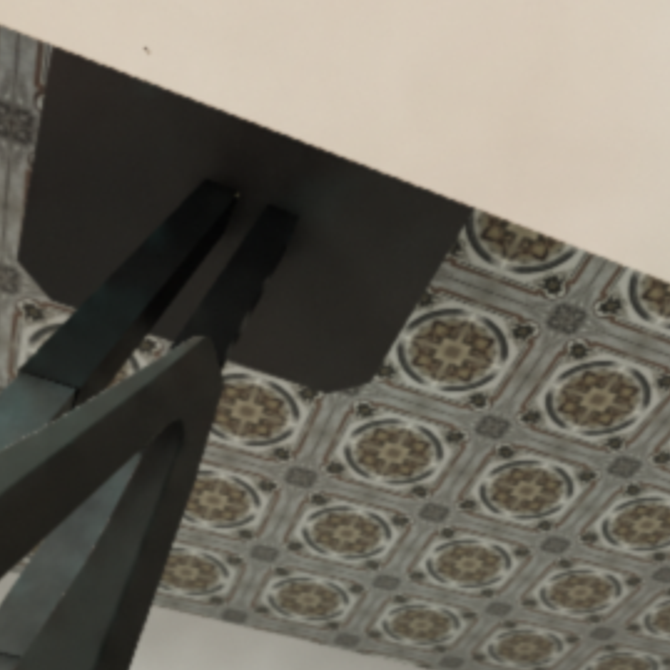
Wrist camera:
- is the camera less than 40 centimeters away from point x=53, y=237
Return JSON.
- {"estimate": false}
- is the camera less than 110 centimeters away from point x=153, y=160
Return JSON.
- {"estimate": true}
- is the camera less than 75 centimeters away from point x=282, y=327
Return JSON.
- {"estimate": false}
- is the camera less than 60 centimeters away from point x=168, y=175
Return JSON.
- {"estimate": false}
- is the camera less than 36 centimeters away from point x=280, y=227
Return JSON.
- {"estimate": false}
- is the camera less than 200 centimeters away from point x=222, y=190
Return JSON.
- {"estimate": true}
